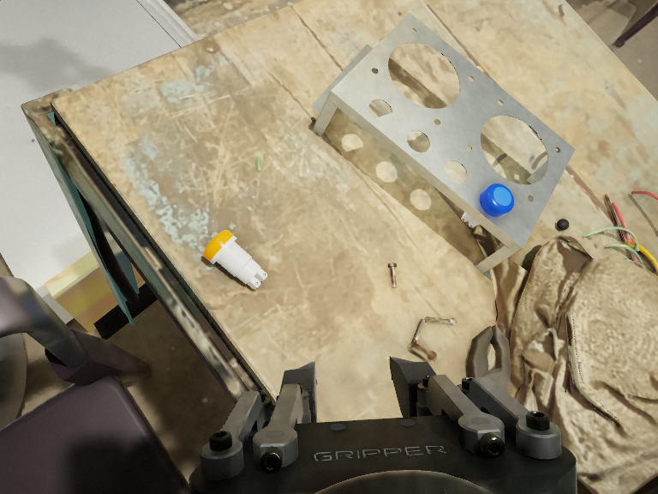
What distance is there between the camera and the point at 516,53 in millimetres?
560

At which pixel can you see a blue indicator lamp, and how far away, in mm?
(498, 202), 374 mm

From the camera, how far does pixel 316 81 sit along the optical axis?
1.494ft

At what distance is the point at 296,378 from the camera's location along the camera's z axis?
0.181 metres

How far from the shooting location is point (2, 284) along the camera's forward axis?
37.1 cm

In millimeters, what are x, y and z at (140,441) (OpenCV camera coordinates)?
(-230, 237, 564)

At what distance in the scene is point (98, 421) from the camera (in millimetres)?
558

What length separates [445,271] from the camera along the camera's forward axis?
42.5 cm

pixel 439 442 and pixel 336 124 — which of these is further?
pixel 336 124

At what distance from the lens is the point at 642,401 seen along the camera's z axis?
35.7cm

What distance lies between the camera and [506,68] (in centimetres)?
54.5

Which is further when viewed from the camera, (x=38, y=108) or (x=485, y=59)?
(x=485, y=59)

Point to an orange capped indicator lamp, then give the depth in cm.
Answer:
[234,262], 34.8 cm

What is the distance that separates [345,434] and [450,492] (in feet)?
0.167

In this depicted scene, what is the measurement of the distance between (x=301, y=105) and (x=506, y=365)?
301mm

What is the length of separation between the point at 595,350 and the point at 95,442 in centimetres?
54.7

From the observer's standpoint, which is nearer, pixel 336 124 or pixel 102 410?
pixel 336 124

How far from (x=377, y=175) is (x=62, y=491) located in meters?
0.500

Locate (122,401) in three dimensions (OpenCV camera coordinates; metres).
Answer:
(-0.257, 0.192, 0.573)
